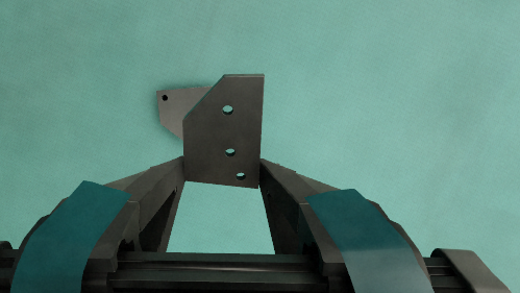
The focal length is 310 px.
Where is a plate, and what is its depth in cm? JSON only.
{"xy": [215, 123], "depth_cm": 14.2}
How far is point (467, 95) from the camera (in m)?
0.25
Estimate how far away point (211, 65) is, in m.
0.25
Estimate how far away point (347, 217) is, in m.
0.09
